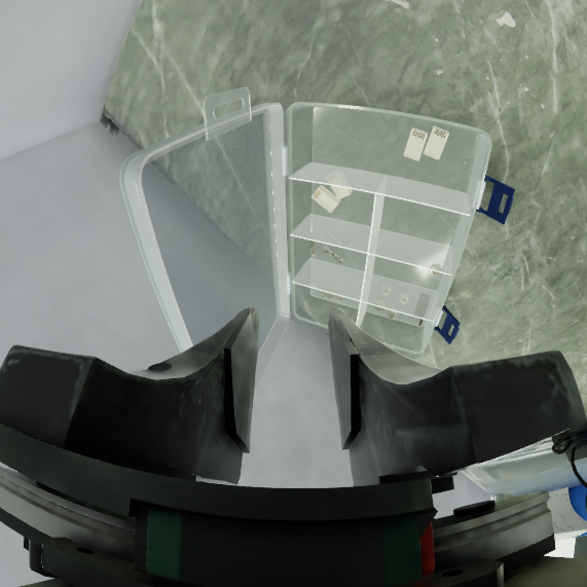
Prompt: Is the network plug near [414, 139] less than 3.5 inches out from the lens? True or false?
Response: false

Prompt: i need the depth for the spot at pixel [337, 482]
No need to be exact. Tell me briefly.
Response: Somewhere near 12 inches.

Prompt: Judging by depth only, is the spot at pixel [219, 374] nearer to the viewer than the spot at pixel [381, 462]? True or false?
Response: false

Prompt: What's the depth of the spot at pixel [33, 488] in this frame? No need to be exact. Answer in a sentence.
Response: It's roughly 1 inch from the lens.

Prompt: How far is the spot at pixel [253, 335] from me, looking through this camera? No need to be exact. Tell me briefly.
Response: 5 inches.

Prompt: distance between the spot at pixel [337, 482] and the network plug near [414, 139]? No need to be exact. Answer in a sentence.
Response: It's about 14 inches.

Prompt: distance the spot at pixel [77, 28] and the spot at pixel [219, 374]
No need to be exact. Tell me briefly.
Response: roughly 14 inches

